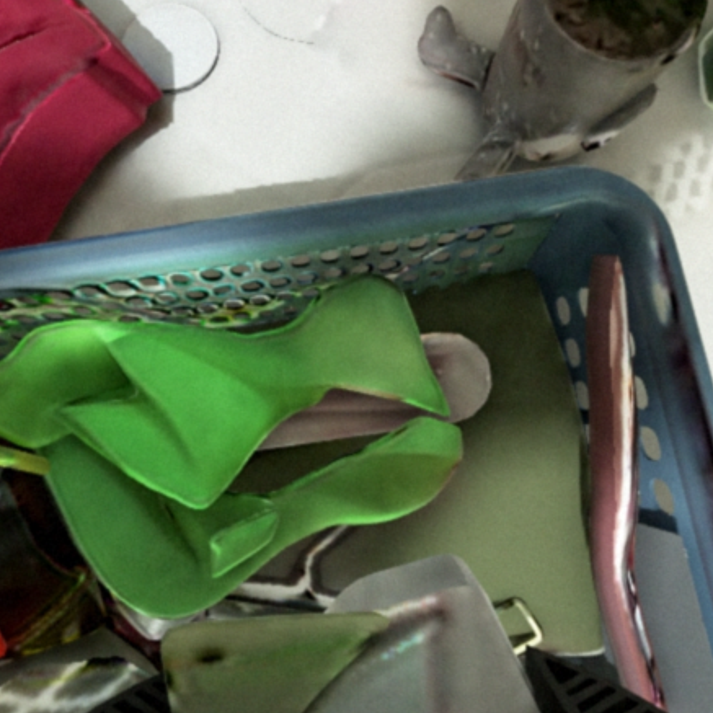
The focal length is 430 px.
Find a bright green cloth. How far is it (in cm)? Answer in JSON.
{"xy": [167, 555], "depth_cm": 12.7}
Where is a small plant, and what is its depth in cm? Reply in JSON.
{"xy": [575, 72], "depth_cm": 15.7}
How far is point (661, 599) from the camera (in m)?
0.14
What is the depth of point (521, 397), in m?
0.17
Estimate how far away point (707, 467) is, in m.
0.12
